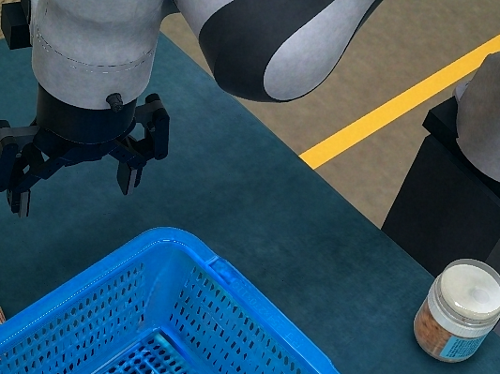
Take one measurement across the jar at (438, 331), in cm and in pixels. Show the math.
True size ≈ 6.6 cm
Edge pixels: (415, 317), (473, 353)
Size in the image = √((473 − 415)² + (353 − 317)²) = 68 px
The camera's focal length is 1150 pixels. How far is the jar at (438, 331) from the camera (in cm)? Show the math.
Depth = focal length × true size / size in the image = 1150 × 6.6 / 68 = 111.6 cm
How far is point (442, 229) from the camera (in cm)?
138.3
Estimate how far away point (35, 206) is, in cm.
114.2
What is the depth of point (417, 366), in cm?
113.1
